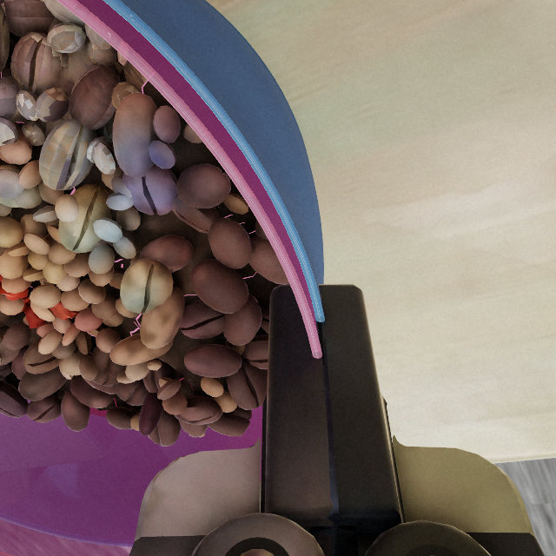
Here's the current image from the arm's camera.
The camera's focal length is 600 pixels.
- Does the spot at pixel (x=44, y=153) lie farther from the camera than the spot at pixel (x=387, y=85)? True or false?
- False
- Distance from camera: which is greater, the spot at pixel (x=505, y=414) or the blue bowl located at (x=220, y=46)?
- The spot at pixel (x=505, y=414)
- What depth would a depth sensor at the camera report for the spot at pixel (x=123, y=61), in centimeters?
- 8.6 centimetres
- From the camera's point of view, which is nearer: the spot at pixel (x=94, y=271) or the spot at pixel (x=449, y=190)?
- The spot at pixel (x=94, y=271)
